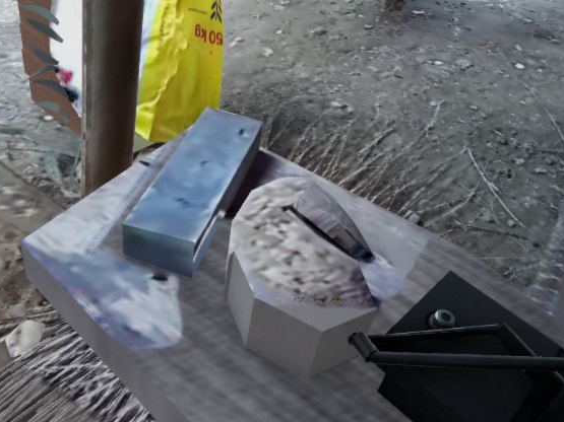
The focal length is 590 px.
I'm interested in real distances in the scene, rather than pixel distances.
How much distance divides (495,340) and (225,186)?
0.170 metres

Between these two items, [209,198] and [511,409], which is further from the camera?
[209,198]

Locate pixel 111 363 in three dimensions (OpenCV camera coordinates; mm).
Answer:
(-91, 82, 319)

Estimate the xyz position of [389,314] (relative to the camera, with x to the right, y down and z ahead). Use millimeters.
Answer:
(61, 58, 340)

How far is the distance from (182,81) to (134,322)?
0.801 metres

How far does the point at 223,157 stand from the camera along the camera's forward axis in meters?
0.377

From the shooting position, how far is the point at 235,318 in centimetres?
31.9

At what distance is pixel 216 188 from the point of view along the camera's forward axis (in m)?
0.353

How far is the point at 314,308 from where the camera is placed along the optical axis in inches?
11.09

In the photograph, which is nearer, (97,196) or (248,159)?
(97,196)

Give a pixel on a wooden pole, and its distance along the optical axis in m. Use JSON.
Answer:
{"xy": [105, 116], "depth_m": 0.732}

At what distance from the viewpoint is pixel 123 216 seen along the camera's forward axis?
364 millimetres

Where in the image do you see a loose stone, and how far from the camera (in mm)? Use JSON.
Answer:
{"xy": [18, 336], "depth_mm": 802}

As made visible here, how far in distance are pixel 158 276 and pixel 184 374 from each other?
6.4cm

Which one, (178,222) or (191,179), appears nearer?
(178,222)

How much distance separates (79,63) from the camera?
3.258 ft

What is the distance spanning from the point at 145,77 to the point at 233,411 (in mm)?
800

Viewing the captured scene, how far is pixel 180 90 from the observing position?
1.053m

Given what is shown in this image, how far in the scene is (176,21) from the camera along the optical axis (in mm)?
982

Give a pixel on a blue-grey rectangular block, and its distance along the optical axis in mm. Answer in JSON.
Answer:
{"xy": [190, 198], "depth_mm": 343}
